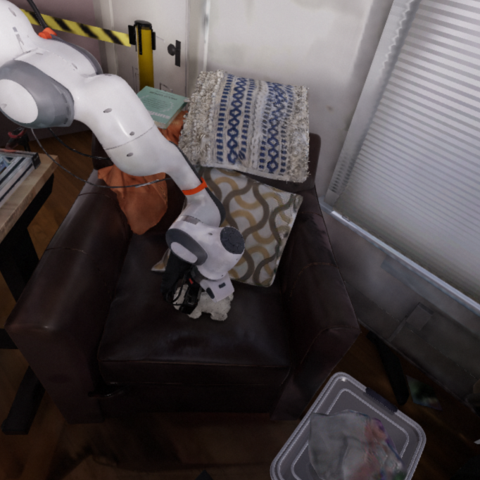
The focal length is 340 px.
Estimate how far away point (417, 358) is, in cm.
161.4
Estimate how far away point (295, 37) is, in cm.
137.2
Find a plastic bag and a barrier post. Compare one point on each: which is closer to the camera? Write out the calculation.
Plastic bag: at (336, 440), depth ≈ 96.4 cm
Barrier post: at (144, 51), depth ≈ 136.8 cm
Comparison: 96.4 < 136.8
Answer: plastic bag
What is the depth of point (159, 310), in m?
1.015
